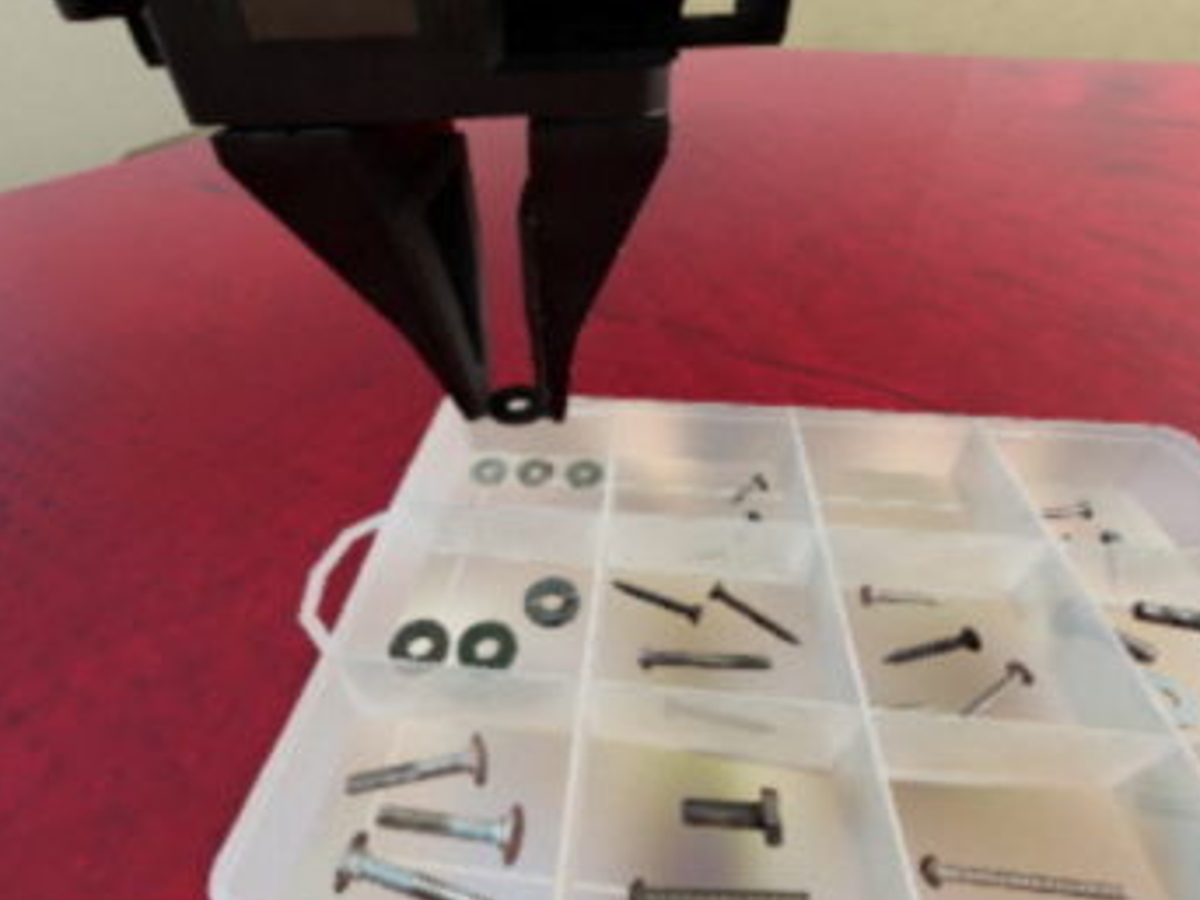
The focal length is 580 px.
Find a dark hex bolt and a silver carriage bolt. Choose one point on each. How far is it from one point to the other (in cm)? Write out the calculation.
Dark hex bolt: at (774, 828), depth ≈ 11.7 cm
Silver carriage bolt: at (404, 880), depth ≈ 11.5 cm
Offset in the image plane ≈ 7.5 cm
Depth offset = 11.7 − 11.5 = 0.2 cm
Total distance = √(offset in the image plane² + depth offset²) = √(7.5² + 0.2²) = 7.5 cm
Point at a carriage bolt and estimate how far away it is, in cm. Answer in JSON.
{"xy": [435, 768], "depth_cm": 13.0}
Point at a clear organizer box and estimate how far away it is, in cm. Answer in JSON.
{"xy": [1054, 814], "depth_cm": 12.6}
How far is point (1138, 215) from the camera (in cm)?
38.5
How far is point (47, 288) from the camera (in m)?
0.326
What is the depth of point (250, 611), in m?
0.174
